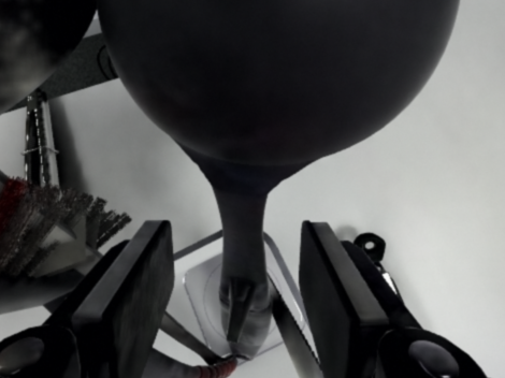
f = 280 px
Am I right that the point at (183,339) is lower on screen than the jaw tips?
Yes.
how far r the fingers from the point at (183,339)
Approx. 0.124 metres.
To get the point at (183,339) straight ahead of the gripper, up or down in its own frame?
Down.
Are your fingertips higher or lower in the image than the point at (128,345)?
Higher.
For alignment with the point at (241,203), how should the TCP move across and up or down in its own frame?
Right 0.002 metres and up 0.012 metres.
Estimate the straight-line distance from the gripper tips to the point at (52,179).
Approx. 0.294 metres.
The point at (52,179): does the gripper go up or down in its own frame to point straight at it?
Down.
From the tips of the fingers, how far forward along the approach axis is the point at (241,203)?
Approx. 0.009 metres.
